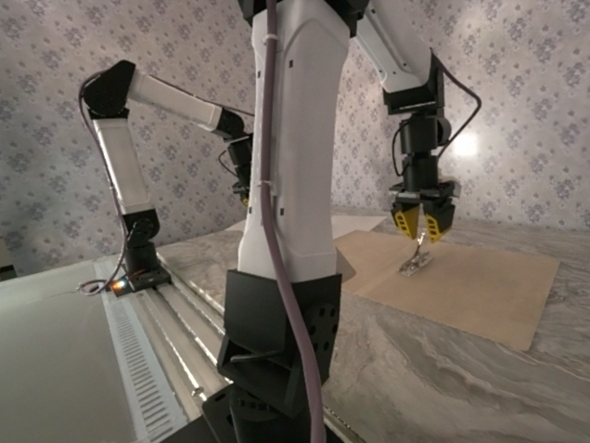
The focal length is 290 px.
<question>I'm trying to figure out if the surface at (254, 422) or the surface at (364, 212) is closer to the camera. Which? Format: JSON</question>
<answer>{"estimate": "surface at (254, 422)"}</answer>
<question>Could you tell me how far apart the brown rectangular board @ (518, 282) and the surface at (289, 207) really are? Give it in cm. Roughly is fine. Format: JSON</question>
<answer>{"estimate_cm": 44}</answer>
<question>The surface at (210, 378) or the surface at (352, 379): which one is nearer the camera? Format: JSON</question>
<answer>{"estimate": "surface at (352, 379)"}</answer>
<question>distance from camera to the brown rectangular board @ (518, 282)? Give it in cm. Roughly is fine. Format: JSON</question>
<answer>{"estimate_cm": 41}</answer>
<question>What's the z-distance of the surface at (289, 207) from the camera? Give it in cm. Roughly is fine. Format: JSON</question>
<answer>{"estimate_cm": 20}</answer>
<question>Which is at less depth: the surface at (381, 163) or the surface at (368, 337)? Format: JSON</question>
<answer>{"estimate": "surface at (368, 337)"}</answer>
